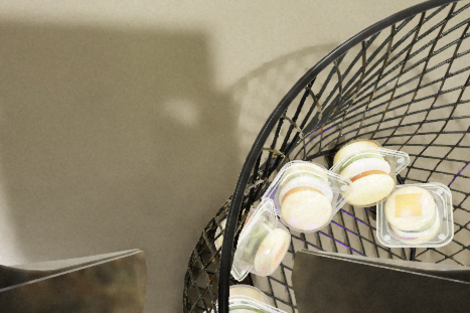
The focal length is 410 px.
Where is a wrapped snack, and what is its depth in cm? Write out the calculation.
Position in the image: (411, 212)
Edge pixels: (415, 184), (415, 247)
Size in the image = 247 − 184 = 63 px
Actual size ≈ 3.3 cm
Depth = focal length × actual size / size in the image = 410 × 3.3 / 63 = 21.5 cm
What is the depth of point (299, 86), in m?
0.107
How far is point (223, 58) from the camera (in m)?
0.214
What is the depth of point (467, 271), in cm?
4.5
